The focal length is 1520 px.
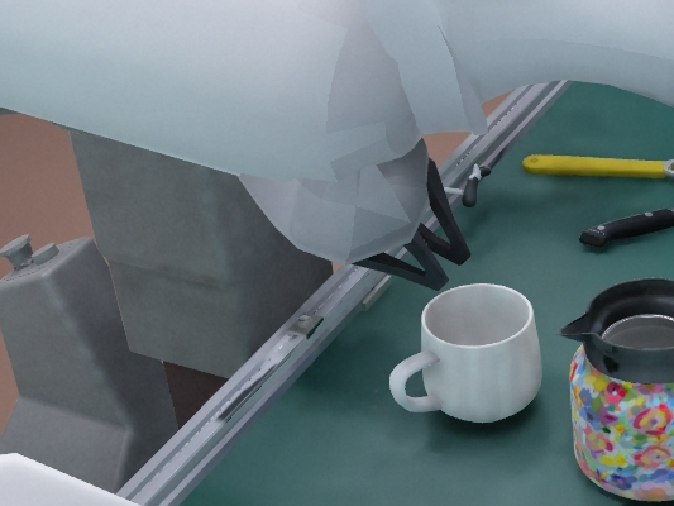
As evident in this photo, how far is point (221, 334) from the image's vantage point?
144.1cm

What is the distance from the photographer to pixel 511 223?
1.433m

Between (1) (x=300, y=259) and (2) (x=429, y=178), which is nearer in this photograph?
(2) (x=429, y=178)

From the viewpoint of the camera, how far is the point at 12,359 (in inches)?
67.70

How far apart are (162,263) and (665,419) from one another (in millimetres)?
552

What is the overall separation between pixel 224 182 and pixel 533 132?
38.5 centimetres

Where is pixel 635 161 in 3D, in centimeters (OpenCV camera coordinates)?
(29.2, -9.0, 148.0)

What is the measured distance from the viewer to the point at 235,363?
1.453 meters

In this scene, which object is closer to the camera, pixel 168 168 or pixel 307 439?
pixel 307 439

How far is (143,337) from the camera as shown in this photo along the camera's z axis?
4.944 ft

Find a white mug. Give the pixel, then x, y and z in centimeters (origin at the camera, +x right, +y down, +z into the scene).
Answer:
[467,338], at (10.6, 6.9, 122.8)

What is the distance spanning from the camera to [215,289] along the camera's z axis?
1411 mm

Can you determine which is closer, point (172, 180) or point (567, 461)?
point (567, 461)

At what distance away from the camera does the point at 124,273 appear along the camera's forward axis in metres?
1.470

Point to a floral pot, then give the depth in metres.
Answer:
[661, 426], 1.041 metres

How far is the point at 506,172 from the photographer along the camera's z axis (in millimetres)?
1514

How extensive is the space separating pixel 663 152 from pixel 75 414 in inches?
27.91

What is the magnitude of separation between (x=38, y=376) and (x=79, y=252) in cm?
16.1

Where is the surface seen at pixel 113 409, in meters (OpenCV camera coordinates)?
(-0.246, 0.171, 1.667)
